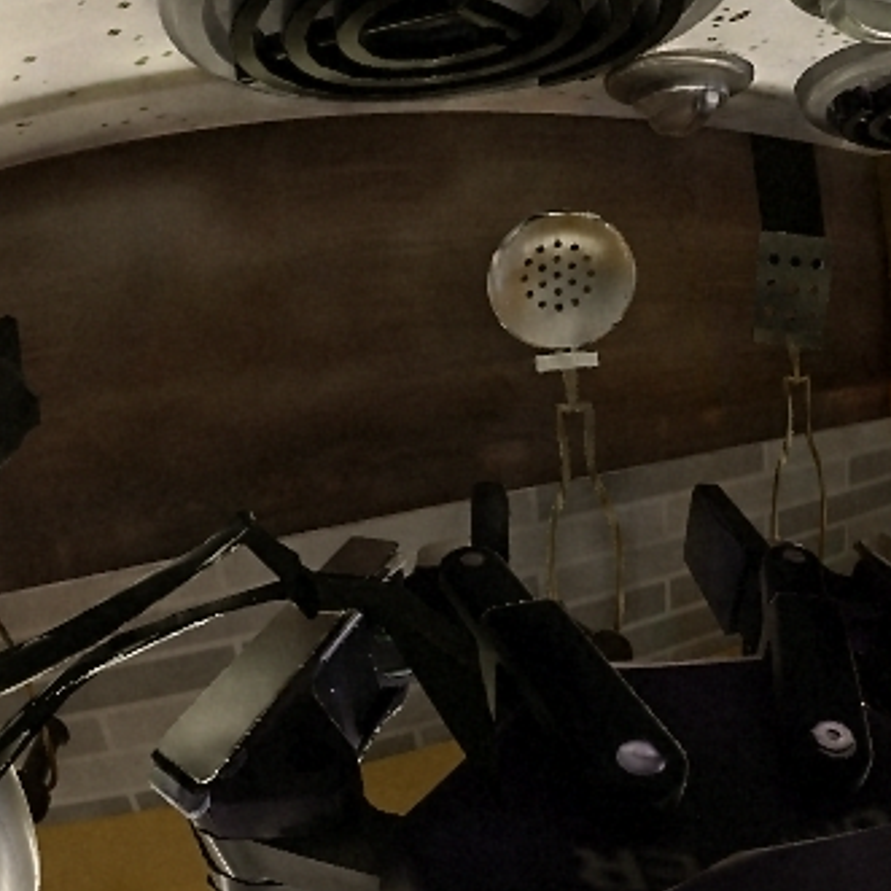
1. Under 0.2 m from my fingertips to the silver hanging utensil near 617,286? Answer yes or no.
yes
2. What is the vertical displacement of the spot at pixel 725,270 from the gripper axis in the end effector's frame?
up 0.050 m
3. How much more must the gripper move forward for its fingers to be level with the spot at pixel 423,343?
0.093 m
4. From the tips of the fingers, how far forward along the approach axis is the spot at pixel 725,270?
0.146 m
5. Before grasping the spot at pixel 889,407, should you move the gripper right? Answer yes or no.
yes
